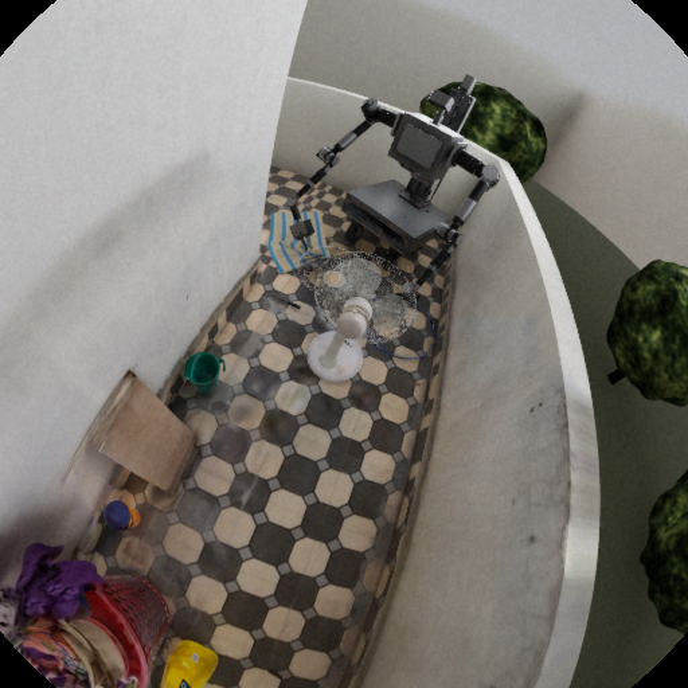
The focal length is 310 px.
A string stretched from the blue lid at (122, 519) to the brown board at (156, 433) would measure 33.0cm.
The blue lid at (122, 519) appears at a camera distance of 70.8cm.
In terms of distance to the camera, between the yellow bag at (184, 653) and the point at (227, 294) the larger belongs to the point at (227, 294).
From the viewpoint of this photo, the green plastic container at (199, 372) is 122.1cm away.
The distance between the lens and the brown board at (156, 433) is 86.7cm.
